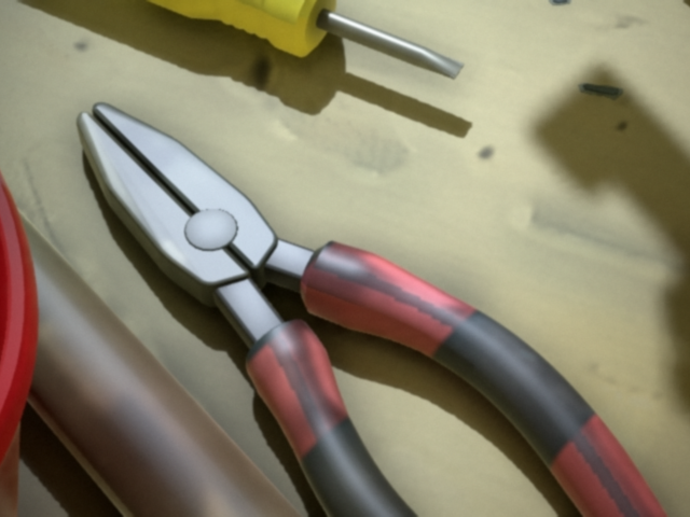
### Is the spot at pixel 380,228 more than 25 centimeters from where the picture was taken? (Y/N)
Y

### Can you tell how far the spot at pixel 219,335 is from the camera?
Around 59.4 centimeters.

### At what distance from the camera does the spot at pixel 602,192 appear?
61.6 centimeters from the camera.

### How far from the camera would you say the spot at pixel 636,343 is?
Roughly 58.7 centimeters from the viewpoint.

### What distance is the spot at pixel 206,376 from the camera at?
Depth: 58.7 centimeters.

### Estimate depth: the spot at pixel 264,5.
I'd estimate 63.4 centimeters.

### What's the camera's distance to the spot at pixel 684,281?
Depth: 59.8 centimeters.

